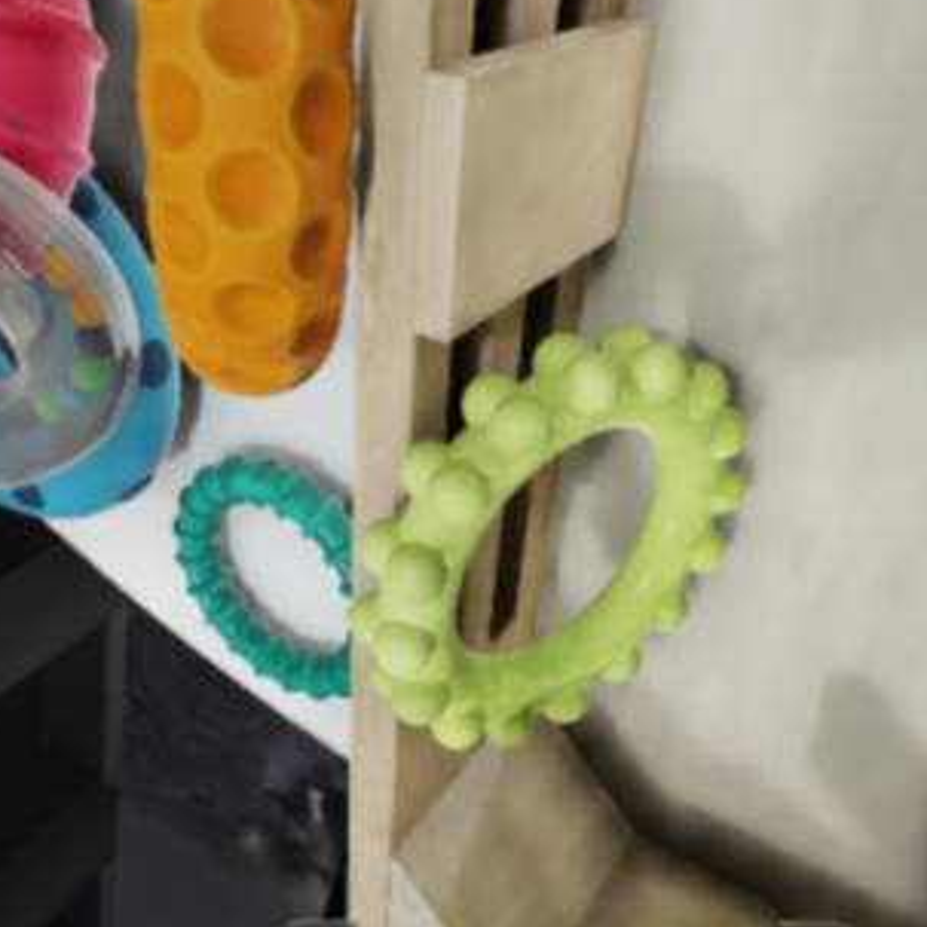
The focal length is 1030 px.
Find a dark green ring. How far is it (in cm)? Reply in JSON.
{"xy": [243, 475], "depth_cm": 22.5}
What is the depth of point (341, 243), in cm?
11.8
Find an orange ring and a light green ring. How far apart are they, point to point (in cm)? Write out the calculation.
Orange ring: at (240, 87), depth ~ 10.0 cm
Light green ring: at (521, 435), depth ~ 12.5 cm
Offset in the image plane ~ 4.4 cm
Depth offset = 12.5 - 10.0 = 2.5 cm
Straight-line distance = sqrt(offset in the image plane**2 + depth offset**2) = sqrt(4.4**2 + 2.5**2) = 5.1 cm
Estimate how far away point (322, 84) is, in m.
0.11
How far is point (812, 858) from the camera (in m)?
0.20
